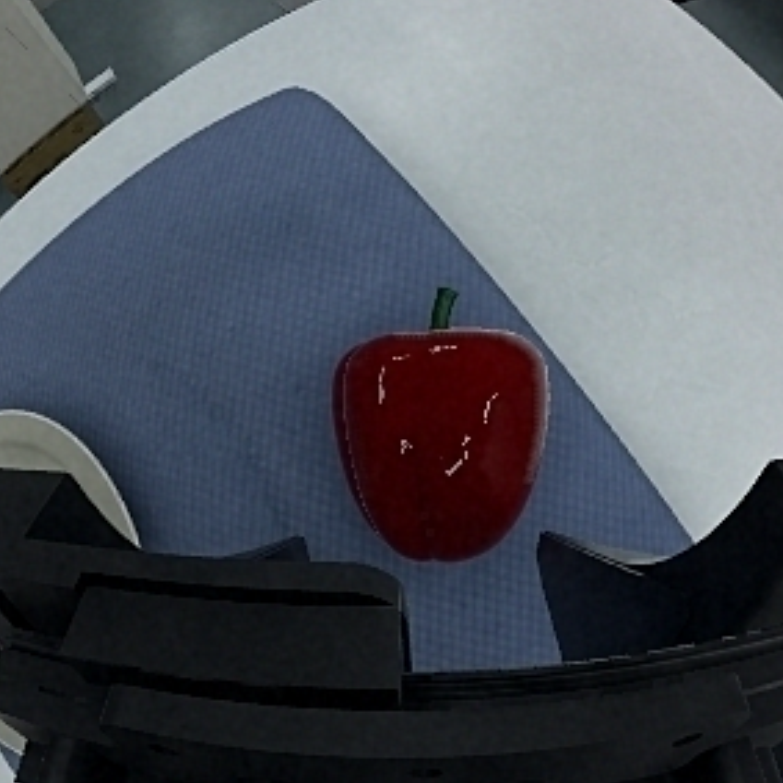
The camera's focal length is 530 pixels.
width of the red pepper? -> approximately 7.8 centimetres
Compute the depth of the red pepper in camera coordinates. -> approximately 16.5 centimetres
